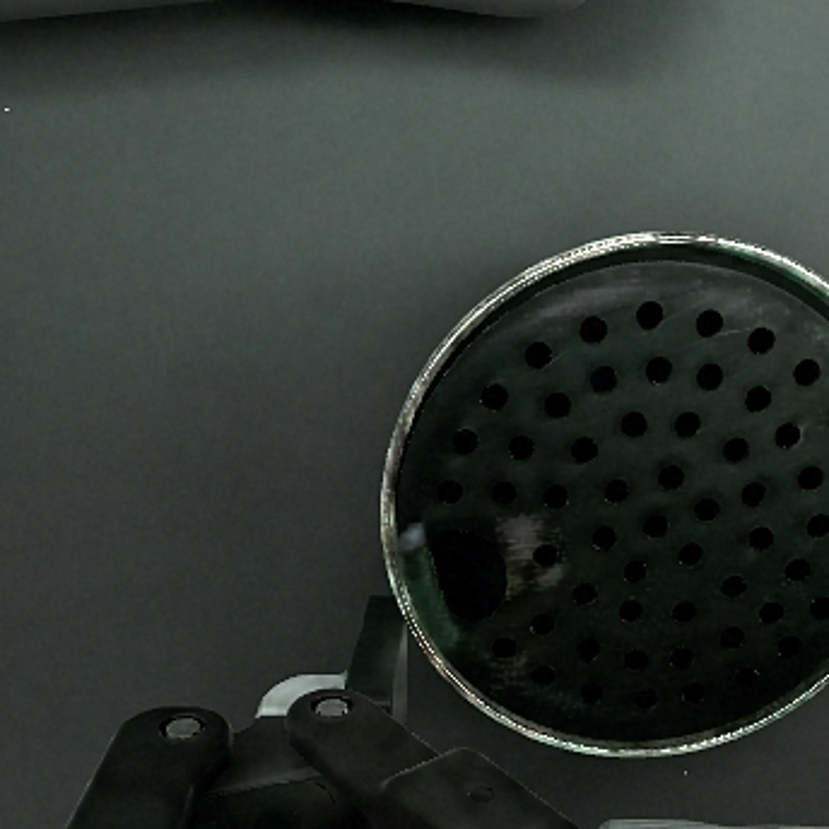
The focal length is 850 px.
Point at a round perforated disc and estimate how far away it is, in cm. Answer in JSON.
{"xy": [760, 647], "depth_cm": 14.9}
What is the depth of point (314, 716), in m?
0.110
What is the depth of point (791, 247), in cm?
16.1
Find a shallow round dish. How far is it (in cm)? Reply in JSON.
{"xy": [512, 295], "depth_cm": 12.6}
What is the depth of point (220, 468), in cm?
17.0
